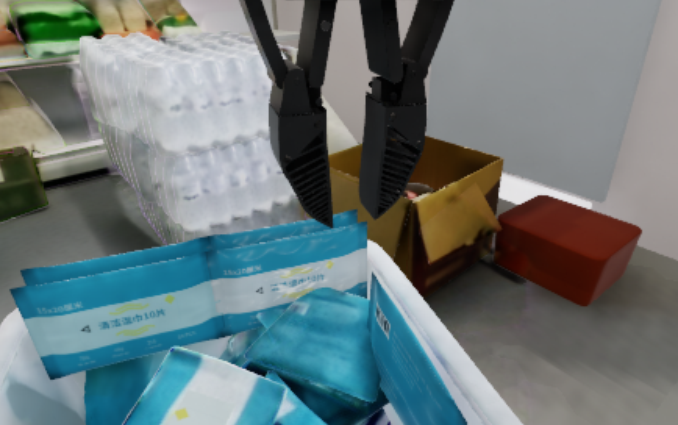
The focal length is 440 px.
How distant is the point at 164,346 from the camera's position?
1.163 feet

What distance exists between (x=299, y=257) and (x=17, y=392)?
0.213 meters

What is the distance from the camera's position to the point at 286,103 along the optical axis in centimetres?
19.0

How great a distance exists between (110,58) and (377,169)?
3.940ft

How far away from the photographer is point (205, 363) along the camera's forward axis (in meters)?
0.293

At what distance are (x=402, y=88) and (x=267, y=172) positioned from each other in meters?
1.013

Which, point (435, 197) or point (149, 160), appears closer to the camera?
point (435, 197)

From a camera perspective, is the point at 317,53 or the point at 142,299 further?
the point at 142,299

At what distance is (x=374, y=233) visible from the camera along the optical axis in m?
1.071

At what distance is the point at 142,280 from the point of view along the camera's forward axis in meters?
0.323

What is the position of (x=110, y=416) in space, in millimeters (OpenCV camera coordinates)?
(-182, 162, 349)

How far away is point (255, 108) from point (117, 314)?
34.90 inches

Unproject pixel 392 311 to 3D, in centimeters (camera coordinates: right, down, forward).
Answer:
(3.6, 6.6, 29.1)

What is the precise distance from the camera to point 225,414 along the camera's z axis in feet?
0.887

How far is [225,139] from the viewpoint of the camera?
1.119 meters

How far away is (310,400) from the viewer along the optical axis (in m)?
0.331

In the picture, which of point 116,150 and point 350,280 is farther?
point 116,150
